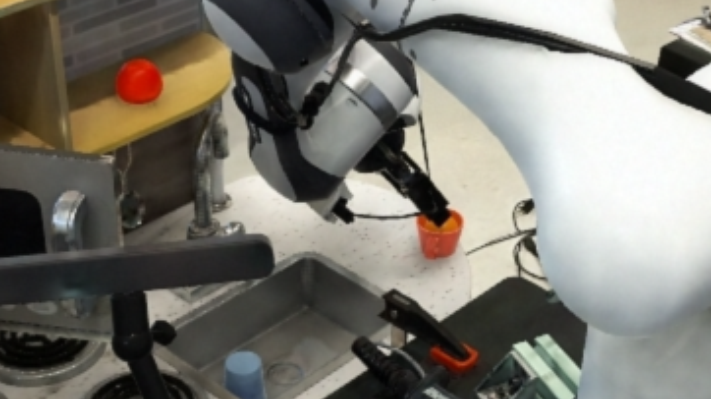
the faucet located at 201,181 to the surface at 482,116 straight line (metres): 0.74
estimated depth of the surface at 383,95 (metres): 1.28
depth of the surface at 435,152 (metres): 2.91
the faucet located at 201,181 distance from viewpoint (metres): 1.49
